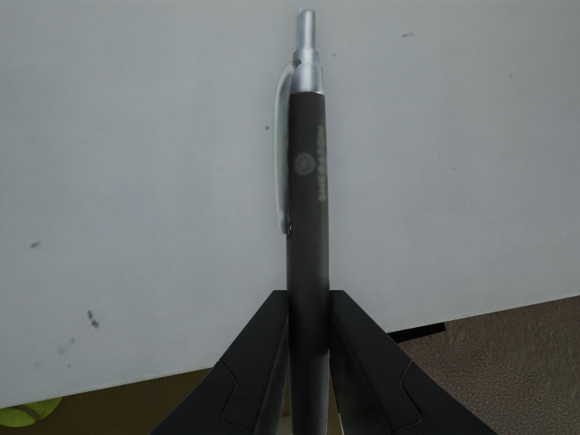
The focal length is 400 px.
depth at the pen seen at (306,174) (millimeters) = 104
the surface at (348,281) to the pen seen at (306,174) straight line (millimeters) = 74
the surface at (228,309) compared to the surface at (315,345), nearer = surface at (315,345)
measured depth of the surface at (54,214) (millimeters) = 163
sensor-to-surface at (254,367) distance (millimeters) = 75
